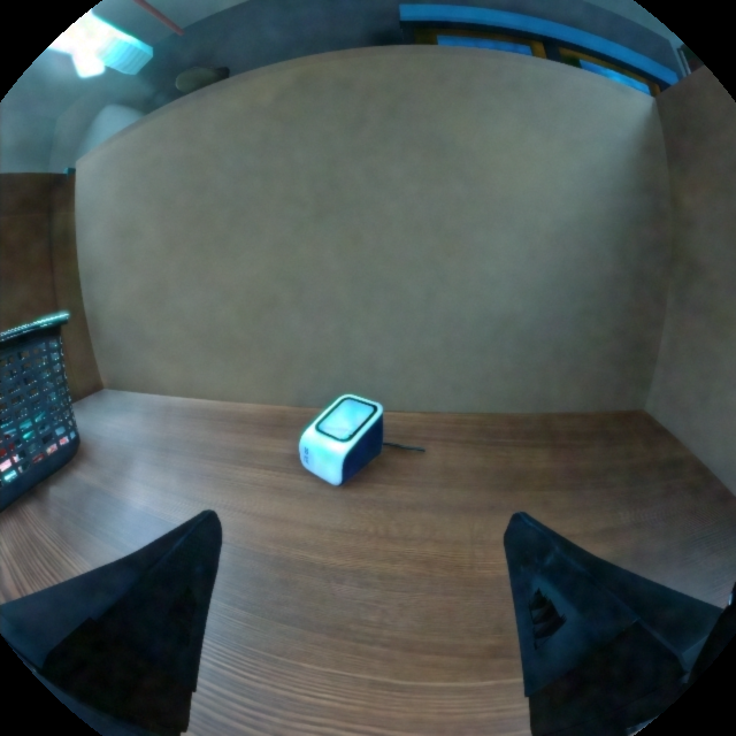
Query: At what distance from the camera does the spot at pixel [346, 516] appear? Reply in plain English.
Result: It's roughly 362 mm from the lens.
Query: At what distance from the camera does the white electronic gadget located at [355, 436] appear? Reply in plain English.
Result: It's roughly 423 mm from the lens.
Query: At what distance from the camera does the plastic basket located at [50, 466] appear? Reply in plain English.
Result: It's roughly 342 mm from the lens.
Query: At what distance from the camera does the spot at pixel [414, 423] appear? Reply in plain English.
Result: It's roughly 591 mm from the lens.
